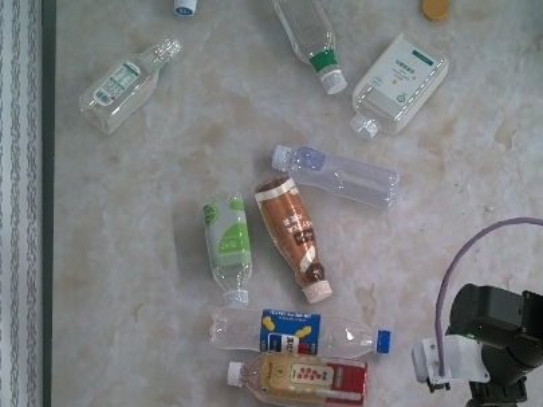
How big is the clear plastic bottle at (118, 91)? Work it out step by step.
Real span ≈ 14.9 cm
Endpoints: (89, 120), (167, 46)
Apparent span = √((167 - 89)² + (120 - 46)²) = 108 px
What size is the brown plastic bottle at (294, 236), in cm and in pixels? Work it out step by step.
Real span ≈ 15.7 cm
Endpoints: (270, 178), (314, 285)
Apparent span = √((314 - 270)² + (285 - 178)²) = 116 px
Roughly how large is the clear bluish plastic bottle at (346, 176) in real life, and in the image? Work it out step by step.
Real span ≈ 16.4 cm
Endpoints: (281, 158), (396, 191)
Apparent span = √((396 - 281)² + (191 - 158)²) = 120 px
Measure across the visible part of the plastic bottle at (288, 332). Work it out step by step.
Real span ≈ 22.3 cm
Endpoints: (210, 327), (380, 338)
Apparent span = √((380 - 210)² + (338 - 327)²) = 170 px
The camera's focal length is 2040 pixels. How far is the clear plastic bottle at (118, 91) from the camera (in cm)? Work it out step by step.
Distance = focal length · real span / apparent span = 2040 · 14.9 / 108 = 281.4 cm
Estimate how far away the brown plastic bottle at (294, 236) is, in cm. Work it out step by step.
Distance = focal length · real span / apparent span = 2040 · 15.7 / 116 = 276.1 cm
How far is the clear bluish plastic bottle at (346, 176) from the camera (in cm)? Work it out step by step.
Distance = focal length · real span / apparent span = 2040 · 16.4 / 120 = 278.8 cm
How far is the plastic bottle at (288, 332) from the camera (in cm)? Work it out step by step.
Distance = focal length · real span / apparent span = 2040 · 22.3 / 170 = 267.6 cm
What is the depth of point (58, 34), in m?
2.886
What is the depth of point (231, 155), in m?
2.820
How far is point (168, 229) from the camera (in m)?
2.781
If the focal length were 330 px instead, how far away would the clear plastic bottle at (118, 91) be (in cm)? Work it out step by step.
Distance = focal length · real span / apparent span = 330 · 14.9 / 108 = 45.5 cm
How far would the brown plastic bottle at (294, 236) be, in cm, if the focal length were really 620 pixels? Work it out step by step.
Distance = focal length · real span / apparent span = 620 · 15.7 / 116 = 83.9 cm
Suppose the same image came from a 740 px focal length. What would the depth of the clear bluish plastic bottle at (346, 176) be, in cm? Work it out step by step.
Distance = focal length · real span / apparent span = 740 · 16.4 / 120 = 101.1 cm
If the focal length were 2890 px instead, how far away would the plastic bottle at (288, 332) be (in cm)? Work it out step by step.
Distance = focal length · real span / apparent span = 2890 · 22.3 / 170 = 379.1 cm
